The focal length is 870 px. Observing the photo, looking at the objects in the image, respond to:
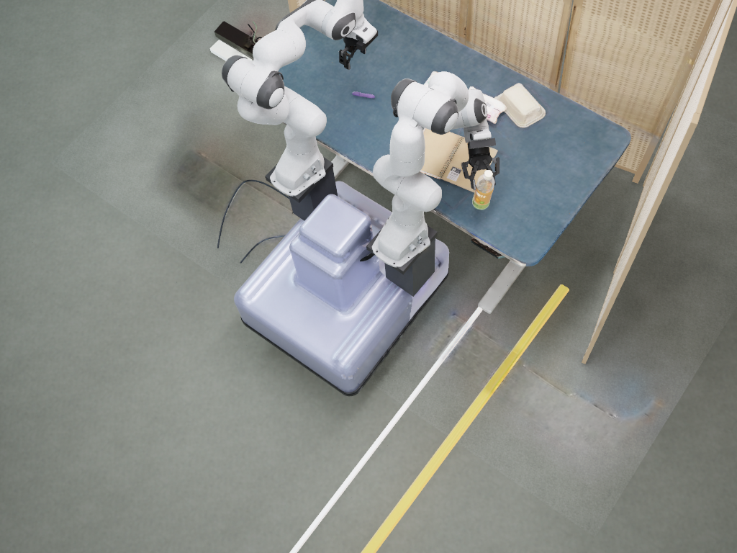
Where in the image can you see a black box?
[247, 50]

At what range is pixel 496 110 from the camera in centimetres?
339.1

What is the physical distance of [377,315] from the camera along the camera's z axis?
343.7 cm

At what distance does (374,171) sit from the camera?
2.893 metres

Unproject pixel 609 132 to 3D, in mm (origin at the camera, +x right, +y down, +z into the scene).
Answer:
(928, -554, 3354)

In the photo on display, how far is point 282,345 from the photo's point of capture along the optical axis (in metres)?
3.593

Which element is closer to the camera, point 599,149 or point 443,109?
point 443,109

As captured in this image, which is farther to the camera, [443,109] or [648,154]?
[648,154]

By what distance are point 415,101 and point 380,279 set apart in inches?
42.39

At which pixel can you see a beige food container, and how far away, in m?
[516, 106], 3.373 m

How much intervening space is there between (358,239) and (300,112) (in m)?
0.523

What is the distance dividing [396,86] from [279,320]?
3.980ft

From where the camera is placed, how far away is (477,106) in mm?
2942

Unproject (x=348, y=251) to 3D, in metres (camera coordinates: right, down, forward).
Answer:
(-0.073, -0.091, 3.196)

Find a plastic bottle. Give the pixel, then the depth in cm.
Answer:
(488, 186), 302.7 cm

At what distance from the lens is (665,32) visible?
10.680 feet

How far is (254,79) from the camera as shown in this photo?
2684mm

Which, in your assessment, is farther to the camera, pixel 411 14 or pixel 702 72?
pixel 411 14

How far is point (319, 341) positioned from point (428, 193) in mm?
892

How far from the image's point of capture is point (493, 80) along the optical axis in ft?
11.476
